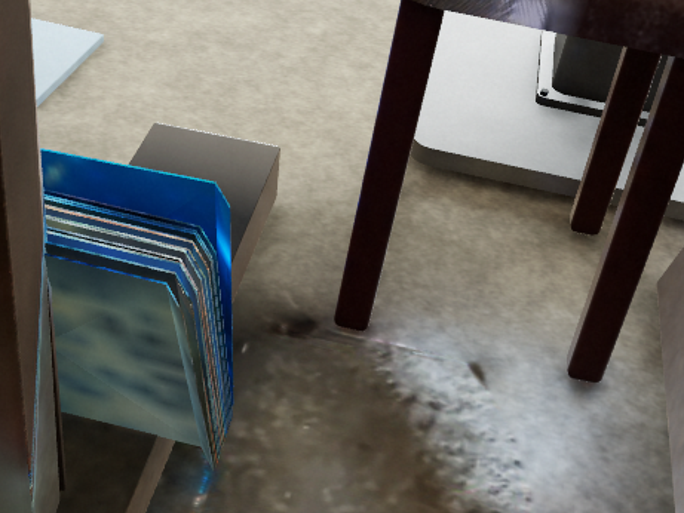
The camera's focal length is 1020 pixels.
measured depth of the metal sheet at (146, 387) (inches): 28.1
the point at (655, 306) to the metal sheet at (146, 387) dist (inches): 23.4
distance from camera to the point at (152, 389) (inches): 28.1
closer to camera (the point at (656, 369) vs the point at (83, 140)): point at (656, 369)
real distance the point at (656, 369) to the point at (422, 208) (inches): 12.3
